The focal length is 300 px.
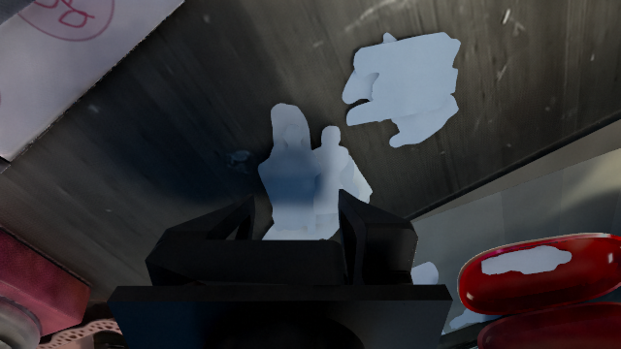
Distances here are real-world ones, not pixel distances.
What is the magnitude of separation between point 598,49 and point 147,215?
0.331m

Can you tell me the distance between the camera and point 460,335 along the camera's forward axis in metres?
0.400

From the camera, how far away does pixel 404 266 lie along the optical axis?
12.3cm

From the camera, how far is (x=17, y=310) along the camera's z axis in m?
0.217

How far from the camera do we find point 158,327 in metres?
0.095

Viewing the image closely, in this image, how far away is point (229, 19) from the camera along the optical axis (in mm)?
162

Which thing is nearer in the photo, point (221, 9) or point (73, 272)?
point (221, 9)

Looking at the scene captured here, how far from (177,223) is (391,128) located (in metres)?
0.178

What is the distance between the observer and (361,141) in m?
0.214

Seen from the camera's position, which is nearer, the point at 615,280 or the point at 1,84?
the point at 1,84

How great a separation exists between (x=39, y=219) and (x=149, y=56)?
0.157 metres

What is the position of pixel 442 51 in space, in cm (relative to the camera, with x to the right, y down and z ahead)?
(7.8, -7.3, 18.0)

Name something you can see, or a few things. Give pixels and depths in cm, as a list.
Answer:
- plastic sheet (536, 169): 24.1 cm

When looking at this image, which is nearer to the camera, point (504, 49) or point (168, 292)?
point (168, 292)

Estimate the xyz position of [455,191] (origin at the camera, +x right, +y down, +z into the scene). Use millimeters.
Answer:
(120, 14, 252)

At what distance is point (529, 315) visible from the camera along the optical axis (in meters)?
0.280

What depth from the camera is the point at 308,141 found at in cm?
20.3

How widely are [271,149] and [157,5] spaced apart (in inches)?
4.02
